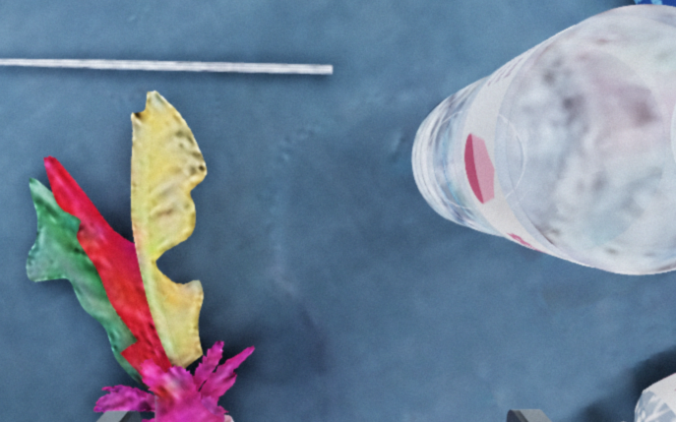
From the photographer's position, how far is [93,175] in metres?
0.306

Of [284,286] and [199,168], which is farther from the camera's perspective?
[284,286]

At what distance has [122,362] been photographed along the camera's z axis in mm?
300

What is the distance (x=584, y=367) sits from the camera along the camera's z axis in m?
0.308

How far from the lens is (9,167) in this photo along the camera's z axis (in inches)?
12.05

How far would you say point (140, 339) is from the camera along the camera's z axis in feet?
0.944

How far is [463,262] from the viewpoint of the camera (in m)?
0.306

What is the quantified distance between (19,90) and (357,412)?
24.4 centimetres

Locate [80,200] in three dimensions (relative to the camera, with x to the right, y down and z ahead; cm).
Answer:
(-12.4, -0.5, 28.3)

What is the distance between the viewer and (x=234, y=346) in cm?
31.1

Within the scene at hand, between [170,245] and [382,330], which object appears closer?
[170,245]

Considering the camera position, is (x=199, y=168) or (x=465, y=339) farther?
(x=465, y=339)

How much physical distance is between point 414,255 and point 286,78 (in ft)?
0.367

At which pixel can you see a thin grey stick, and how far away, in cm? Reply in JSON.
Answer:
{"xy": [72, 62], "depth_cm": 29.6}

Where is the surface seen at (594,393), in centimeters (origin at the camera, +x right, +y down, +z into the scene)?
(13.4, 9.5, 30.9)

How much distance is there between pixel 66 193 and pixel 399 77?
173mm

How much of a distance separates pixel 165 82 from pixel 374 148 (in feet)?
0.368

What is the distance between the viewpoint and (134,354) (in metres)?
0.289

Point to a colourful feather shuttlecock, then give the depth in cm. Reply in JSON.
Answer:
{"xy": [147, 332], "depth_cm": 28.6}
